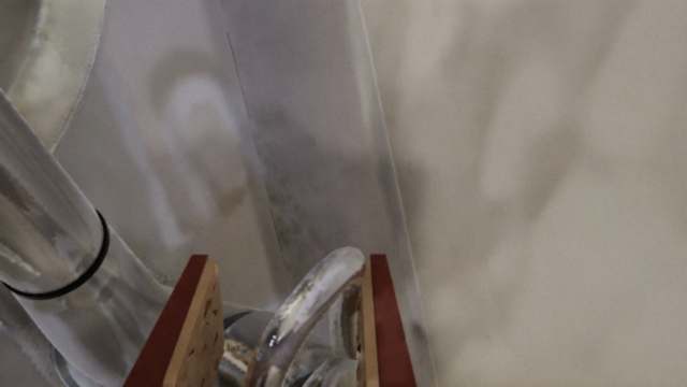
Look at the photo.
Relative to the camera, is the spot at pixel column 67, row 76 nearer than the spot at pixel column 87, row 273? Answer yes or no.
Answer: No.
how far away is the spot at pixel column 57, row 266 from the camera in this shot
Answer: Its depth is about 6.1 in.
Estimate the camera's range to the spot at pixel column 3, row 73.
Answer: Depth: 10.2 in.
How far does the camera sit from the spot at pixel column 43, row 176?
Answer: It's roughly 5.6 in from the lens.
How far would I have to move to get from the spot at pixel column 43, row 176 to the spot at pixel column 3, row 73 in a straight line?
Answer: About 5.5 in.
Checking: how far is the spot at pixel column 346, row 258 from my camera right now?
Answer: The camera is 4.5 in from the spot at pixel column 346, row 258.
Depth estimate for the spot at pixel column 304, row 328, please.
Answer: Roughly 4.2 in.
